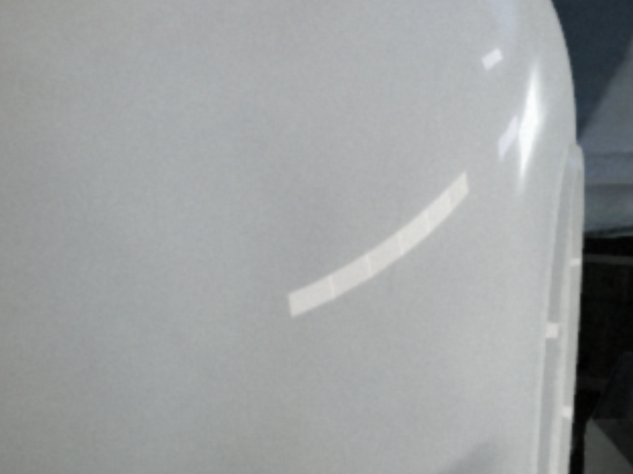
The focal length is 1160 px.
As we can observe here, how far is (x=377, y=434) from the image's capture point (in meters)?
0.11

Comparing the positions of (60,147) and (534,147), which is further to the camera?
(534,147)

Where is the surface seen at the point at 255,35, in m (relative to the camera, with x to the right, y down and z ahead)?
(-0.006, -0.020, 0.115)

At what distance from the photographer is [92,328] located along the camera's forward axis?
4.06 inches

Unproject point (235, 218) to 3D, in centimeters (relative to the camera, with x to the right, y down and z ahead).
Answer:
(-0.8, -0.2, 10.8)

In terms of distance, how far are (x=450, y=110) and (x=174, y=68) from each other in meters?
0.03

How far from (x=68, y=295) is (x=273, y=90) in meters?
0.03

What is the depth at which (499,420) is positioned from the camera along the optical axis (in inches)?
4.87

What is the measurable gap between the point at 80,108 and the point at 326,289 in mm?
29

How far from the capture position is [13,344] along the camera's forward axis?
10.2 cm

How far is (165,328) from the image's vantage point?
0.343ft

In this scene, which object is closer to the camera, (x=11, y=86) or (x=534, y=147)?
(x=11, y=86)

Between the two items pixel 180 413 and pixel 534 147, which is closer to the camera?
pixel 180 413

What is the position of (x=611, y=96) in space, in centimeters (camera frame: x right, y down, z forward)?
(14.0, -6.7, 55.8)

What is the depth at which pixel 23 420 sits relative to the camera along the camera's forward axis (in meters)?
0.10

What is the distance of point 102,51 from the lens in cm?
10.9

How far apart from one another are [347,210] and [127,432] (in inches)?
1.17

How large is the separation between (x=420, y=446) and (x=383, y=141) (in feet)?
0.10

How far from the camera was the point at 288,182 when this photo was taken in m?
0.11

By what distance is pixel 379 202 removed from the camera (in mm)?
114
